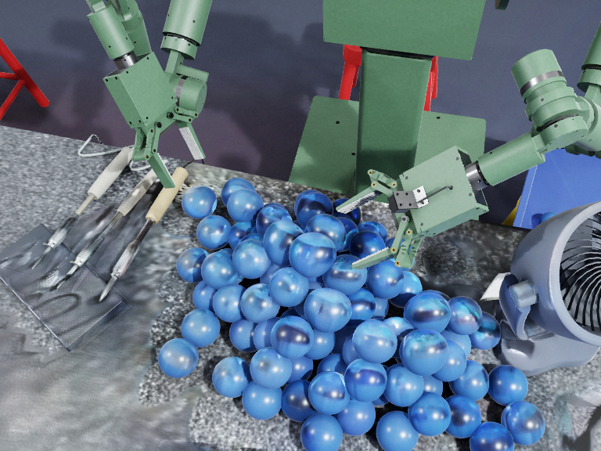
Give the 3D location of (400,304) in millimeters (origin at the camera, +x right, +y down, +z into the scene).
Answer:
(169, 134, 1055)

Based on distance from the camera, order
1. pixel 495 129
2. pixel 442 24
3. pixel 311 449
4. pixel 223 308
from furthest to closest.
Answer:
pixel 495 129
pixel 442 24
pixel 223 308
pixel 311 449

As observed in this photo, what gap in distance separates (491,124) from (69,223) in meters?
1.65

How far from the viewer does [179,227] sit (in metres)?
1.20

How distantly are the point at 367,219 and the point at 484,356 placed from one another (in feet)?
1.09

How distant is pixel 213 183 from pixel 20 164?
0.40 meters

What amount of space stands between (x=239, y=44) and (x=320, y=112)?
0.83 meters

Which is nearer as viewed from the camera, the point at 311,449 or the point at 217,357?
the point at 311,449

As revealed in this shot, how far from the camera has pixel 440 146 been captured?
6.066ft

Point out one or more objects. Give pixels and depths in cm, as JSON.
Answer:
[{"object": "grey table fan", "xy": [555, 279], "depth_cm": 82.1}]

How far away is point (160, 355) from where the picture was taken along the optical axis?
3.298 ft

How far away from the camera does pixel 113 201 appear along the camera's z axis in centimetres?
123.9

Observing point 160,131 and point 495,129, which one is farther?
point 495,129

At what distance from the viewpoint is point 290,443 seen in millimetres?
964

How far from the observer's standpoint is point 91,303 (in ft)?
3.59

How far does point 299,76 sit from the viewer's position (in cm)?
248.7

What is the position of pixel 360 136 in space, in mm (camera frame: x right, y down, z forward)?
(143, -212, 1492)

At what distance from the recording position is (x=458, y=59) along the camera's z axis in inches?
98.78
